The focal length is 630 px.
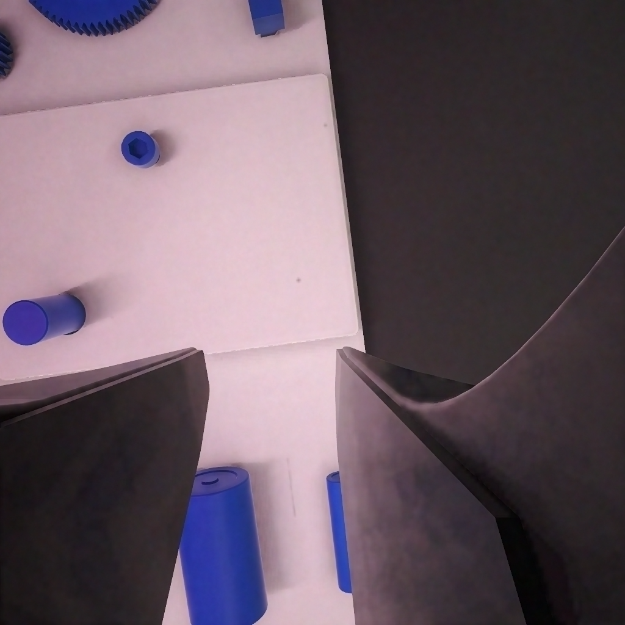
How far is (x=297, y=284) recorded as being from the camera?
256mm

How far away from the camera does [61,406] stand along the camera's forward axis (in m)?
0.054

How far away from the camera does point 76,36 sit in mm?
260

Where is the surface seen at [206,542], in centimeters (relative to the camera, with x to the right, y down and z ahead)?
(-4.1, 9.0, 24.5)

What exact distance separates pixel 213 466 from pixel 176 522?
18.6 cm

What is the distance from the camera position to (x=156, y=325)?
0.844ft

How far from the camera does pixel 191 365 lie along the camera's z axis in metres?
0.102

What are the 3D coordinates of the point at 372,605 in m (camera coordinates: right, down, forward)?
(0.007, 0.032, 0.068)

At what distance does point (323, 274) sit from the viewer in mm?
256

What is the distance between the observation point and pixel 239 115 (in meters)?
0.250

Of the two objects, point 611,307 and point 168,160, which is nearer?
point 611,307

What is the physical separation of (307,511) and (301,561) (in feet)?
0.075

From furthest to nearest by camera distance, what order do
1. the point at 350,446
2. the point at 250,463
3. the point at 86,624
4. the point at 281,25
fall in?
the point at 250,463, the point at 281,25, the point at 350,446, the point at 86,624

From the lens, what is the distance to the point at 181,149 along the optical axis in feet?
0.824

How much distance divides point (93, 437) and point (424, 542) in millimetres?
36

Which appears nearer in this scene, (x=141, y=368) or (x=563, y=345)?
(x=563, y=345)

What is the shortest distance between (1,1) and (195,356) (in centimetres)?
23.1
